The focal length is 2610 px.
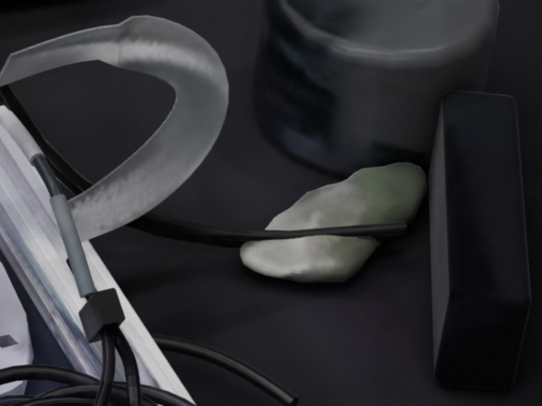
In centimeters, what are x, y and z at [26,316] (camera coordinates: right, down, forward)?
(-10.0, 4.6, 106.3)

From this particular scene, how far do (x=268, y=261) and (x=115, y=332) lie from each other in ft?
0.557

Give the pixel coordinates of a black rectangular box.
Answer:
(487, 224)

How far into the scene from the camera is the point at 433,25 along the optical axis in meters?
1.174

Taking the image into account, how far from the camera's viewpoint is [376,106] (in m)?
1.169

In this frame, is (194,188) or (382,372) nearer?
(382,372)

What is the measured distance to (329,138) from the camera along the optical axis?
1.185 m

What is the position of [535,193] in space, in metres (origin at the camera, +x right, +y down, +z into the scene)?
(0.123, -0.004, 1.207)

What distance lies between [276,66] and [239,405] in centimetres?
18.5

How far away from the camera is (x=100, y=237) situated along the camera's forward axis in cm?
114.8

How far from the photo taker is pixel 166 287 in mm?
1127

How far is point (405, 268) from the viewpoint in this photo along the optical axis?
1.155m

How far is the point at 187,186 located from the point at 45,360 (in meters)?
0.148

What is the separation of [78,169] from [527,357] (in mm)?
223

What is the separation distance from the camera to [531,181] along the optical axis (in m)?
1.214

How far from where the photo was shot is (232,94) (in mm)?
1242

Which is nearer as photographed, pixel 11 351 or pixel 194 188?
pixel 11 351
